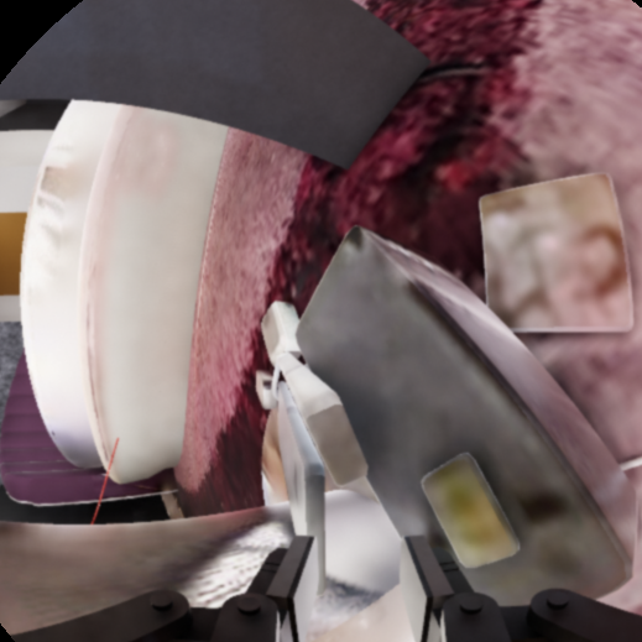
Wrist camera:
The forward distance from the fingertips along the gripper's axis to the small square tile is three centimetres.
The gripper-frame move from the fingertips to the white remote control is one centimetre left, five centimetres up and one centimetre forward.
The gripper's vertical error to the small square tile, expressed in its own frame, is fourteen centimetres up.
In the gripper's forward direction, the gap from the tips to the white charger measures twenty-five centimetres.
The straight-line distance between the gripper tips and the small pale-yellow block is four centimetres.
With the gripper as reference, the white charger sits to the left.
